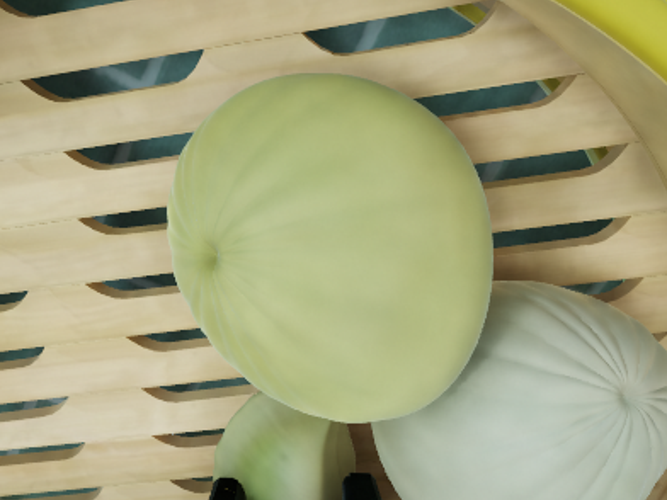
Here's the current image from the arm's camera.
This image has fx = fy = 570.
How far is the green round bun @ (380, 262) from point (623, 55), in centimeters? 4.2 cm
What's the 3D distance the white round bun @ (535, 398) to point (330, 298), in centimeters? 3.5 cm
Which one's nearer, point (393, 55) or point (450, 172)? point (450, 172)
Looking at this photo, what's the depth of the green round bun @ (380, 262), in centimeters? 6.5 cm
What's the distance to the white round bun @ (535, 398) from the camera position, in centimeters? 8.2 cm
I need to know which of point (330, 298) and point (609, 313) is farther from the camera. point (609, 313)
